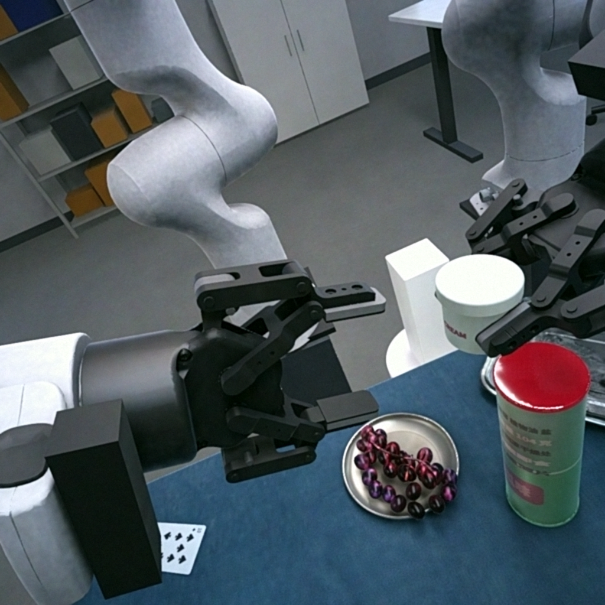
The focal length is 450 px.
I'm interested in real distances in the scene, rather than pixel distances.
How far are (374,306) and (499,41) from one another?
1.714ft

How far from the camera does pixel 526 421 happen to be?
354 millimetres

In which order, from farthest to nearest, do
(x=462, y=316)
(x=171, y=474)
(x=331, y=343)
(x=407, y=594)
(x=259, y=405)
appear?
(x=331, y=343) → (x=171, y=474) → (x=407, y=594) → (x=462, y=316) → (x=259, y=405)

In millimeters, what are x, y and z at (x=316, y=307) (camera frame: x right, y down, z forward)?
(7, 3, 244)

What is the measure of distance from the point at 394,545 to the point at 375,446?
0.10 meters

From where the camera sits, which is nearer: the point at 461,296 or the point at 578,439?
the point at 461,296

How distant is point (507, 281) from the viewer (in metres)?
0.28

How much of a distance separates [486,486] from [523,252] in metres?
0.31

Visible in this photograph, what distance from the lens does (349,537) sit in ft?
1.67

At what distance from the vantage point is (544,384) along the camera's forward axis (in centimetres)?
34.9

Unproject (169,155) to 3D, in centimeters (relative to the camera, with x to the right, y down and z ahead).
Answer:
(-15.9, -17.6, 54.6)

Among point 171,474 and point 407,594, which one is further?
point 171,474

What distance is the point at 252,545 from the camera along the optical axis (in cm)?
53.9

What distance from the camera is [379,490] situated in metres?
0.51

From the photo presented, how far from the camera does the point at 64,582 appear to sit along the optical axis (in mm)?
180

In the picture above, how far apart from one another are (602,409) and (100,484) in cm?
54.8

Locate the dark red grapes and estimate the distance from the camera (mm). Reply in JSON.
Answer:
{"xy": [432, 475], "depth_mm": 485}

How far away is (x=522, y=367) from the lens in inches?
14.41
